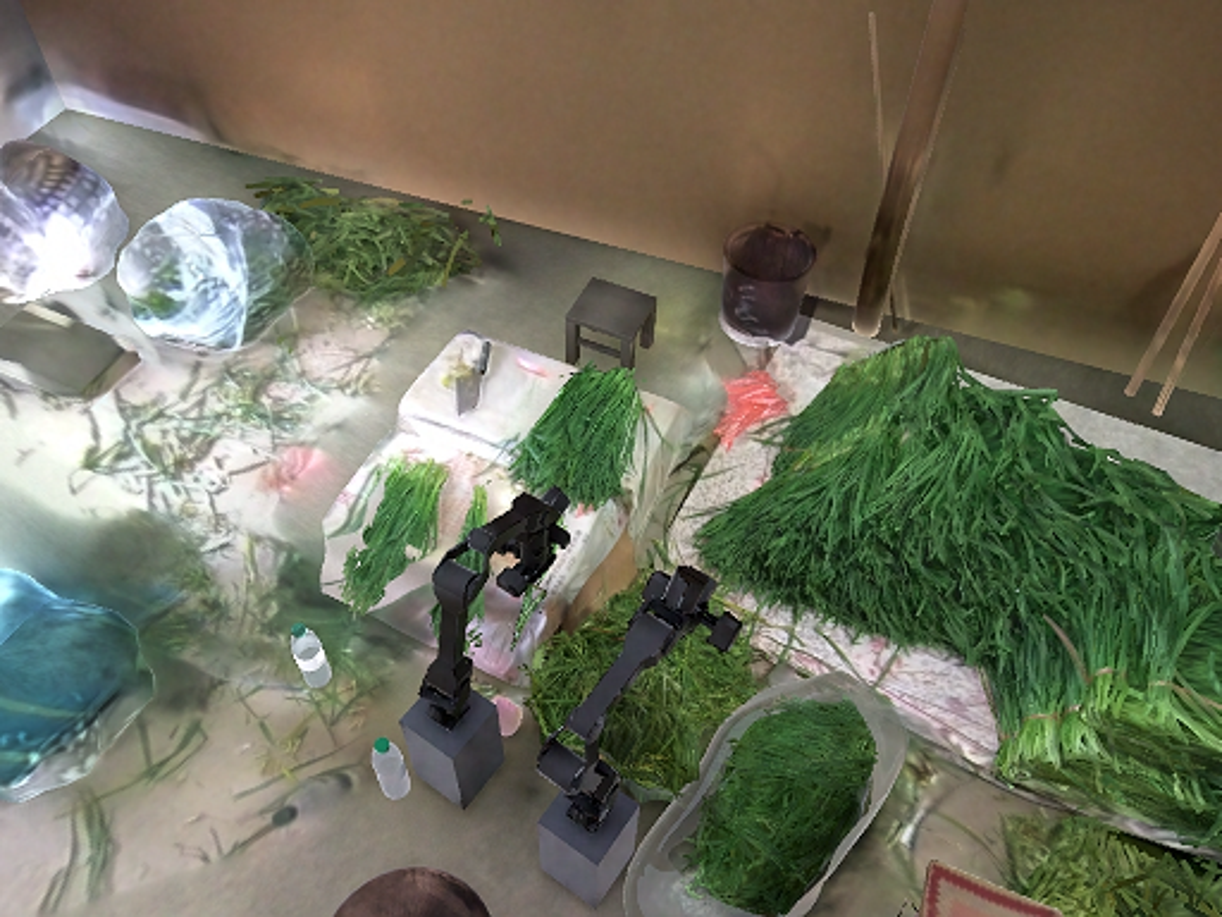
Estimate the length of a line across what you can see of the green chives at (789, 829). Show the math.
Real size ~ 35.1 cm
Edges: (699, 768), (839, 863)
Apparent size = sqrt((839 - 699)**2 + (863 - 768)**2) = 169 px
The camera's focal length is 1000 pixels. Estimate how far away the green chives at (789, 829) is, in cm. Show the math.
Distance = focal length * real size / apparent size = 1000 * 35.1 / 169 = 207.7 cm
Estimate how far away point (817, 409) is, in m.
2.851
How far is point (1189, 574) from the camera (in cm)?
217.2
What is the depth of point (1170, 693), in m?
2.065
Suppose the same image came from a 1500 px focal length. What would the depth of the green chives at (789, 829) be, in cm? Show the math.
Distance = focal length * real size / apparent size = 1500 * 35.1 / 169 = 311.5 cm
